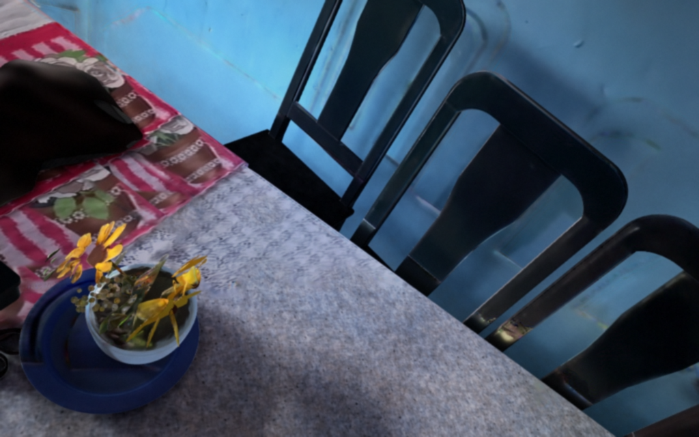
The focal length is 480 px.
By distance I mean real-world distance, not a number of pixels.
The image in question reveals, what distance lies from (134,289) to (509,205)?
60.6 cm

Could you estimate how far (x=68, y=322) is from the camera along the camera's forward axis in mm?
604

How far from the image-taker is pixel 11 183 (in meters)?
0.69

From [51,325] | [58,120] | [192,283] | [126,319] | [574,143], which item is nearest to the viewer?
[192,283]

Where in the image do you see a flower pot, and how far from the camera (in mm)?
[165, 301], 484 mm

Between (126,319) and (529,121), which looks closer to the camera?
(126,319)

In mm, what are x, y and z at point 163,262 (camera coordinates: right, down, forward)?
(-235, 56, 604)

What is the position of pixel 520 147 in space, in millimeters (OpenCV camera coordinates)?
(281, -117, 786)

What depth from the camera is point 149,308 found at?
19.12 inches

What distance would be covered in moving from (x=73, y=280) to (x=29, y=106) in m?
0.46

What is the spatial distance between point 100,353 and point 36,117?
1.414 ft

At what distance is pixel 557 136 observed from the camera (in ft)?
2.43

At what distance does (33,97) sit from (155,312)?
553mm

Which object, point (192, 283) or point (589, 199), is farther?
point (589, 199)

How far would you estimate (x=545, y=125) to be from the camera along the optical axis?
746 mm

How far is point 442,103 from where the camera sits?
2.742 ft

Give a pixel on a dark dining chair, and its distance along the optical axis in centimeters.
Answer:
(540,147), 76.1 centimeters

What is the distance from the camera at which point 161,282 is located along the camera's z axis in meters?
0.60

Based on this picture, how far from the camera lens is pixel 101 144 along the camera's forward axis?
800mm
